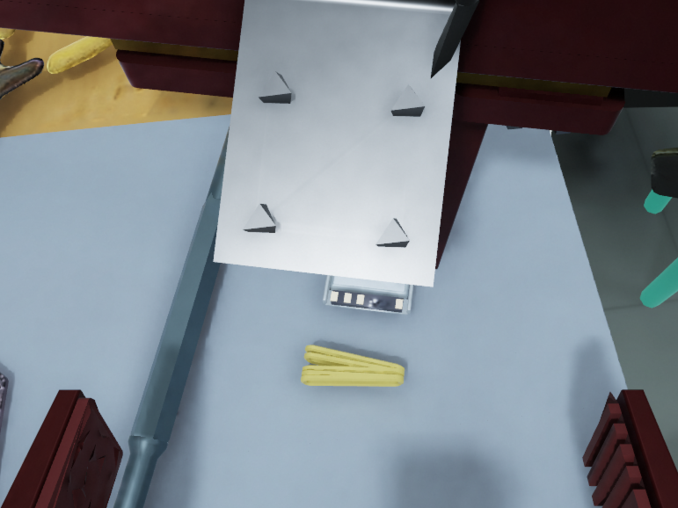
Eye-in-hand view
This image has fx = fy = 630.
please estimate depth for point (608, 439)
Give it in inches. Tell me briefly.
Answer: Point (608, 439) sits about 4.3 in away.
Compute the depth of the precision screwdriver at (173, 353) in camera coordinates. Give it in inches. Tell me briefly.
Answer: About 6.3 in.
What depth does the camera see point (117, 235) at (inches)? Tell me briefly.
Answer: Close to 7.3 in.
